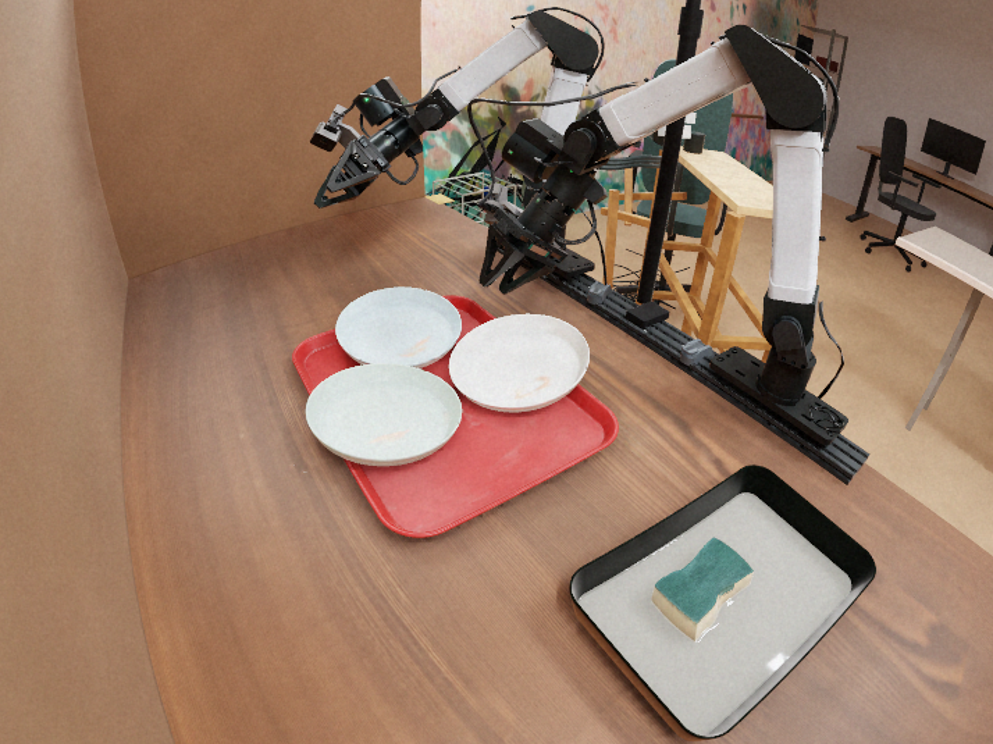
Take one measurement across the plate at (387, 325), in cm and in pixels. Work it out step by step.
Real size ≈ 18.4 cm
Opposite edges: (336, 322), (460, 331)
Apparent size = √((460 − 336)² + (331 − 322)²) = 124 px
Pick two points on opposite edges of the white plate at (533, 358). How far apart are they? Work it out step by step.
Real size ≈ 18.3 cm
Opposite edges: (449, 362), (587, 362)
Apparent size = 587 − 449 = 138 px
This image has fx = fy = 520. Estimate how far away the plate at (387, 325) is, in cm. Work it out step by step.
Depth = focal length × real size / apparent size = 520 × 18.4 / 124 = 77.2 cm
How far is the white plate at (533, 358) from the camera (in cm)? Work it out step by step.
Depth = focal length × real size / apparent size = 520 × 18.3 / 138 = 69.0 cm
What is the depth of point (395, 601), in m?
0.423
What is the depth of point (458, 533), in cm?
49.1
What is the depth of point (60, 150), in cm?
47.9
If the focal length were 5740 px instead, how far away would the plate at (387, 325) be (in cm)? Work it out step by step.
Depth = focal length × real size / apparent size = 5740 × 18.4 / 124 = 851.7 cm
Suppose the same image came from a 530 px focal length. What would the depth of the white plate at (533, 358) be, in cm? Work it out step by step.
Depth = focal length × real size / apparent size = 530 × 18.3 / 138 = 70.3 cm
